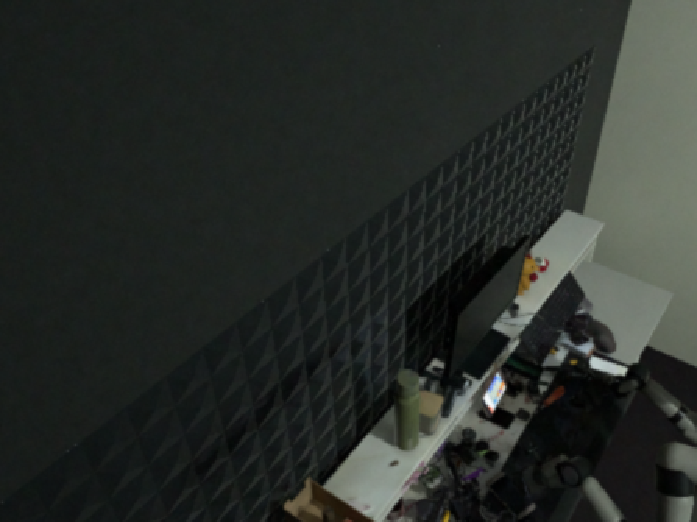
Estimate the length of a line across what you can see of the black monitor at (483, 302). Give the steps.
Actual size: about 40.3 cm
Edge pixels: (466, 373), (496, 250)
Size in pixels = sqrt((496 - 466)^2 + (373 - 250)^2) = 127 px
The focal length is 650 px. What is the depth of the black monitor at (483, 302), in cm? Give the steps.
Depth = focal length * actual size / size in pixels = 650 * 40.3 / 127 = 206.3 cm
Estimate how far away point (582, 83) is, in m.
2.517
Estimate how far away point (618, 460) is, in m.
2.965
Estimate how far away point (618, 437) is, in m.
3.065
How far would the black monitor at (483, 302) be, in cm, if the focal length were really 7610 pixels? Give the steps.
Depth = focal length * actual size / size in pixels = 7610 * 40.3 / 127 = 2414.8 cm
